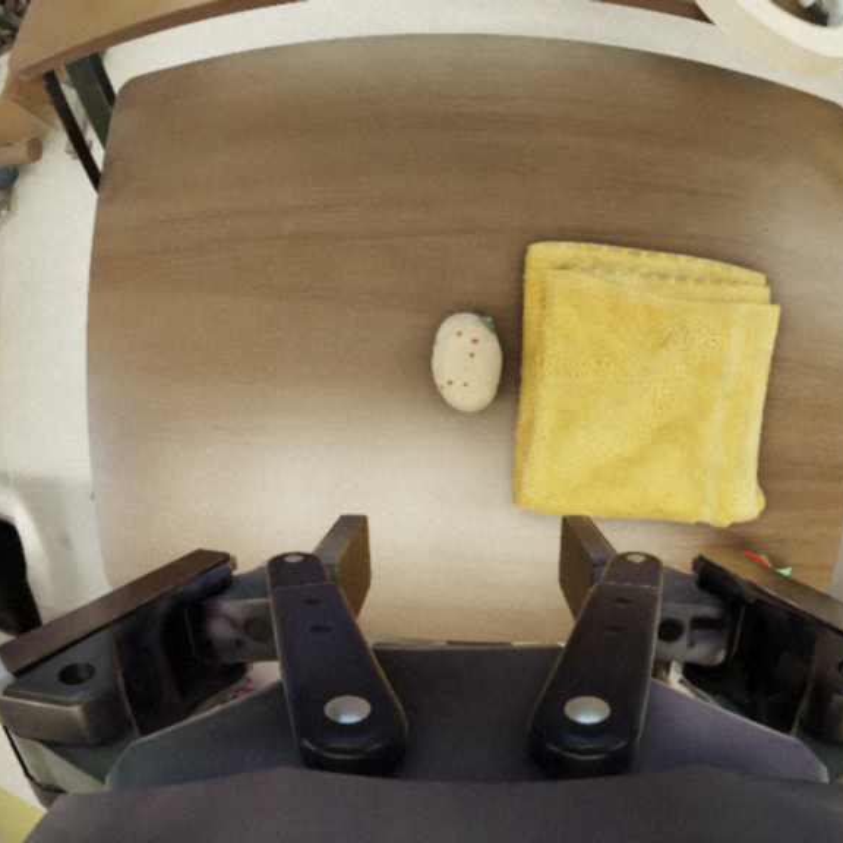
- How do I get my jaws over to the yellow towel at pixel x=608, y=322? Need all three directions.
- 89 millimeters to the right, 80 millimeters up, 169 millimeters forward
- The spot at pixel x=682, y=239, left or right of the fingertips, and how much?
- 150 millimeters to the right
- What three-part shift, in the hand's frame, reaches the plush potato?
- 2 millimeters to the left, 56 millimeters up, 156 millimeters forward
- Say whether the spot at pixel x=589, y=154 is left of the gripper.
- No
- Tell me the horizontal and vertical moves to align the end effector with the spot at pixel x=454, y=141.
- 7 millimeters to the left, 207 millimeters up
